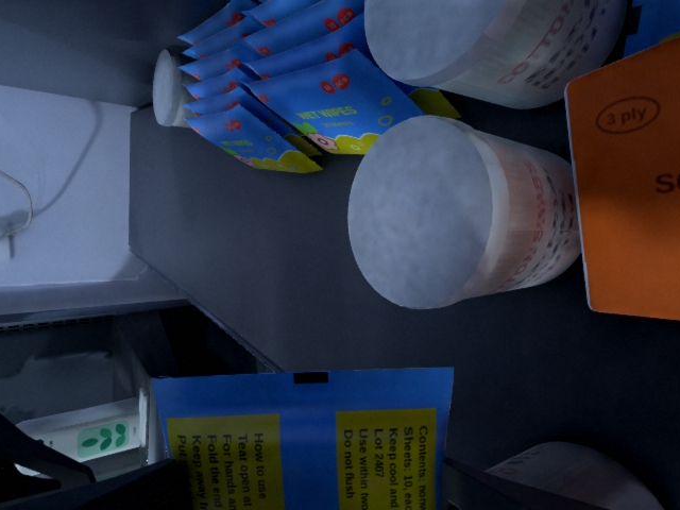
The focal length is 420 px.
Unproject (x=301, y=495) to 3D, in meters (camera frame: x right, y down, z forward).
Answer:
(-0.011, 0.070, 0.121)

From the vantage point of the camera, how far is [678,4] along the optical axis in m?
0.16

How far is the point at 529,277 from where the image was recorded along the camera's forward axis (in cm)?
17.9

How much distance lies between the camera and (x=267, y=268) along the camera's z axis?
1.404 feet

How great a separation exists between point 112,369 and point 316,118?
925 mm

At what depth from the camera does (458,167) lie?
0.15m

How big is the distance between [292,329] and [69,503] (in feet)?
1.04

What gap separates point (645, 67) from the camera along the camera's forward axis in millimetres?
134

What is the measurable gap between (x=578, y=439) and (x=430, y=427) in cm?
11.9

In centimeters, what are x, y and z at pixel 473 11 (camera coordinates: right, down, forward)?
(4.4, -8.0, 14.1)

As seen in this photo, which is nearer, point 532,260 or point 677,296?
point 677,296

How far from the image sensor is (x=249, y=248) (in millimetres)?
459

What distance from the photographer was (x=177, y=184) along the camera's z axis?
2.137 ft

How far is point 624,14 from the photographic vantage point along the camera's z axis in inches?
6.93

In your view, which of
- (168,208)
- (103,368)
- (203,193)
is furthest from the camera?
(103,368)

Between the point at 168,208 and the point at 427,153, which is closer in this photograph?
the point at 427,153

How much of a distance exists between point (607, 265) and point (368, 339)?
0.18 m
